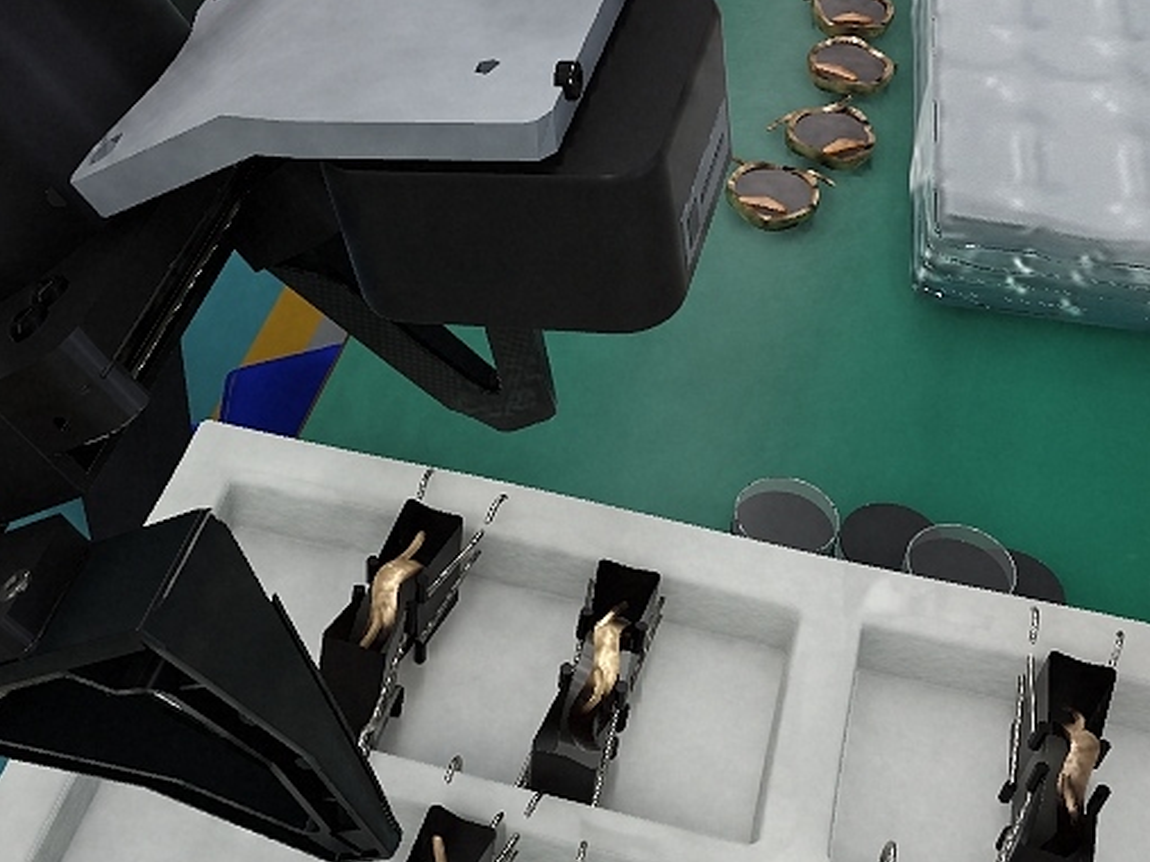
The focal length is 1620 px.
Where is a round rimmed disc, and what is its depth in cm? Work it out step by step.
Location: (826, 62)
Endpoints: (808, 65), (898, 65)
Span in the image = 898 - 808 = 90 px
Actual span ~ 4.5 cm
Distance = focal length * actual span / span in the image = 1620 * 4.5 / 90 = 81.0 cm
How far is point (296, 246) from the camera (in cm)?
24.1
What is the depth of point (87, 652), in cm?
19.8
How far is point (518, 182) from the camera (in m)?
0.180
